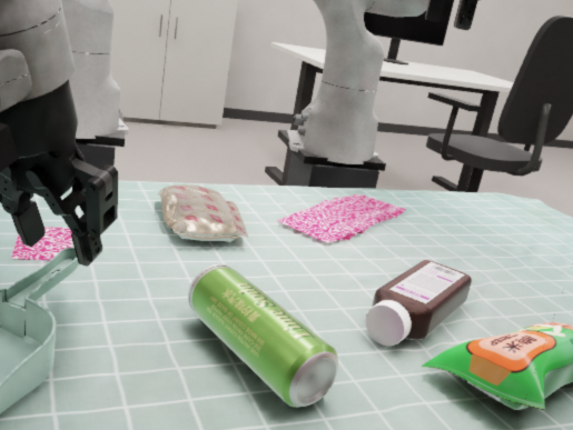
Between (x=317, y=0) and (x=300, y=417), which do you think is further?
(x=317, y=0)

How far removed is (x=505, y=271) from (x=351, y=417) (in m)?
0.43

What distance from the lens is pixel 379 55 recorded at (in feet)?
3.75

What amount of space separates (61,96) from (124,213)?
14.14 inches

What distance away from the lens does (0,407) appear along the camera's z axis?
41.0 cm

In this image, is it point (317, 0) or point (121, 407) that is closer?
point (121, 407)

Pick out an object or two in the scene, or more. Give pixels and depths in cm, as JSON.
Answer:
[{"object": "dark brown bottle", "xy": [430, 301], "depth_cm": 59.9}, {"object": "pink patterned rectangle", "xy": [296, 221], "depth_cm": 84.3}, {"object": "shiny patterned pouch", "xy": [213, 213], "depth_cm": 74.7}, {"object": "green drink can", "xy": [294, 379], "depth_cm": 44.7}]

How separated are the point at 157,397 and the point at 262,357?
83 mm

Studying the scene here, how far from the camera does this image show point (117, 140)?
1065 millimetres

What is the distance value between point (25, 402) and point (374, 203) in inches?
26.00

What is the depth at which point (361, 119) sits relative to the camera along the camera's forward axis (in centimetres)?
117.3

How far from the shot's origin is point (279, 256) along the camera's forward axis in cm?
73.9

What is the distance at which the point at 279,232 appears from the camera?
0.81 metres

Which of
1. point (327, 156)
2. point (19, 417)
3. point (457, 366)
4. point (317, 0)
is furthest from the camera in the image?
point (327, 156)

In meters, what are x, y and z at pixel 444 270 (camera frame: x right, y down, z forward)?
(0.176, 0.062, 0.682)

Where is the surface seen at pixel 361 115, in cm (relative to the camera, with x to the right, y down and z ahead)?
(14.2, -19.0, 117.0)

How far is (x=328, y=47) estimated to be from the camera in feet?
3.79

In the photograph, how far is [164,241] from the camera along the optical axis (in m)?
0.72
